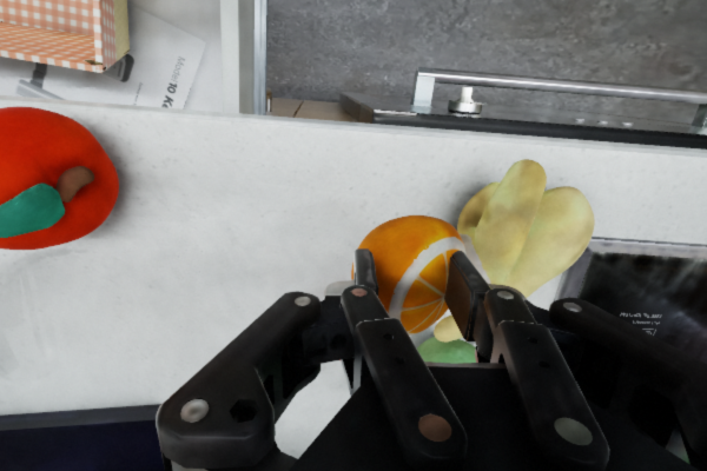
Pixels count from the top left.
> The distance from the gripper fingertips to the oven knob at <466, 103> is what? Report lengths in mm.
318
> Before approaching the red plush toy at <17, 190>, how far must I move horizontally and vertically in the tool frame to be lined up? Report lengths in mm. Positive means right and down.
(-187, -29)
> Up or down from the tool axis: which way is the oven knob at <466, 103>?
up
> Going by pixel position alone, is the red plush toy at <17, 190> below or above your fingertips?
above
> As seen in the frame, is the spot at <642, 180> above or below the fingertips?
above
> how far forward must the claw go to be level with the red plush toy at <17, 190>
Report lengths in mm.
23
